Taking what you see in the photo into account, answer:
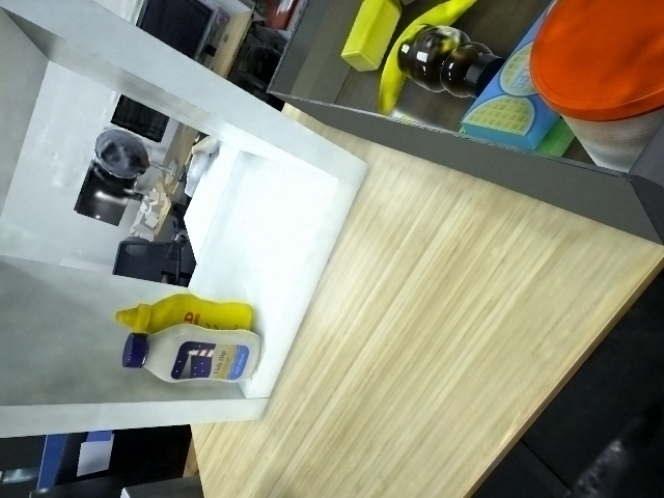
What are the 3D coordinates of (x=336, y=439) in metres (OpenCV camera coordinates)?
(0.005, 0.221, 0.399)

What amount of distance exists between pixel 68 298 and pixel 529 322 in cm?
64.2

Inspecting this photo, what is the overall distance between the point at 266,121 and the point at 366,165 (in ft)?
0.509

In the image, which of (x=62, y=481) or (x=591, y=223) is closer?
(x=591, y=223)

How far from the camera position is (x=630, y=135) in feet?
0.617

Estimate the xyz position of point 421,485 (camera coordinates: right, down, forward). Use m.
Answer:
(0.081, 0.214, 0.312)

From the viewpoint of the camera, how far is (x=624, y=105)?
0.161 m

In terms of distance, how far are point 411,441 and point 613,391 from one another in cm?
102.9

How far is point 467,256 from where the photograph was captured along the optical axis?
1.093 feet

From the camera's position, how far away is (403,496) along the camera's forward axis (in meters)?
0.322

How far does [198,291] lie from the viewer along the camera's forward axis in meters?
0.734

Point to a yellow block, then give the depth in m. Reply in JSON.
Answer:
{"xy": [382, 24], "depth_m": 0.487}

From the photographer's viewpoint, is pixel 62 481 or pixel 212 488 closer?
pixel 212 488

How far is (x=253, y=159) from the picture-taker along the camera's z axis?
0.686 meters

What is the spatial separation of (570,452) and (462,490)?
1.059m

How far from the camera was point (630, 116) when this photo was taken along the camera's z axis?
173 mm

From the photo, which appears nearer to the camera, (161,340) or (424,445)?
(424,445)

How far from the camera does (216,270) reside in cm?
68.9

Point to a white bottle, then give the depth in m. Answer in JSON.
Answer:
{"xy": [215, 359], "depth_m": 0.446}
